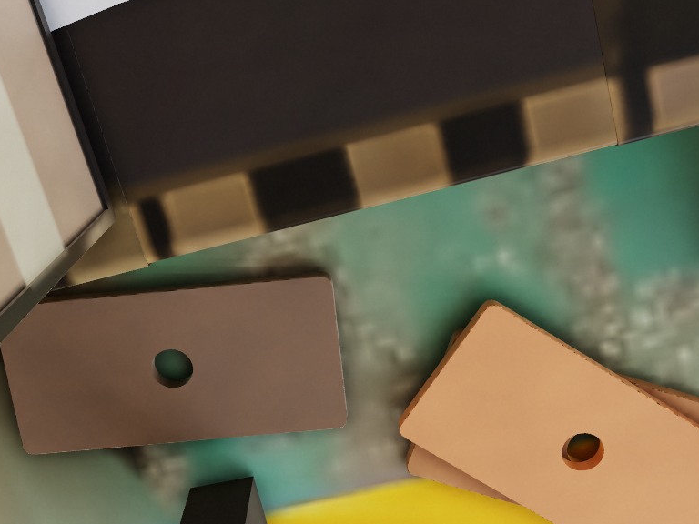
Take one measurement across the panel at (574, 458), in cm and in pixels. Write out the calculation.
Real size: about 10.2 cm
Endpoints: (540, 515), (624, 378)
Size in the image = sqrt((624 - 540)^2 + (515 - 378)^2) = 161 px
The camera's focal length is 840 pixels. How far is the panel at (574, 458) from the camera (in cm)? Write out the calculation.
Distance = focal length * real size / size in the image = 840 * 10.2 / 161 = 53.2 cm
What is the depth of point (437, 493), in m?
0.535
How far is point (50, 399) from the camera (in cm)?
51.4
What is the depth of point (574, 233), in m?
0.488
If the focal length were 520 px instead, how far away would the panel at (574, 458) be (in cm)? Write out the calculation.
Distance = focal length * real size / size in the image = 520 * 10.2 / 161 = 32.9 cm
